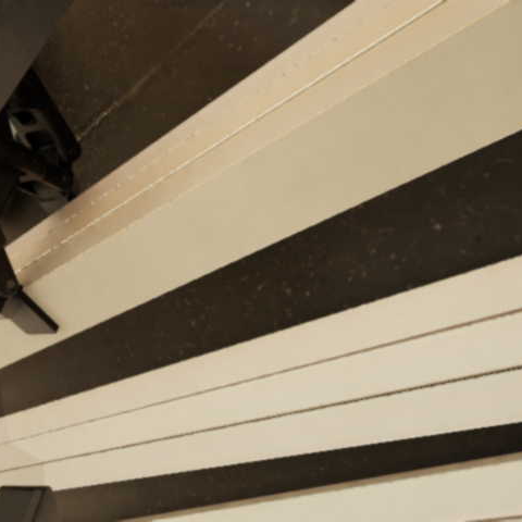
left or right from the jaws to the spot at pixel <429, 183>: right
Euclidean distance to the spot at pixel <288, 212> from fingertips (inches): 6
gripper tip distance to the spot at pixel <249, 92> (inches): 8
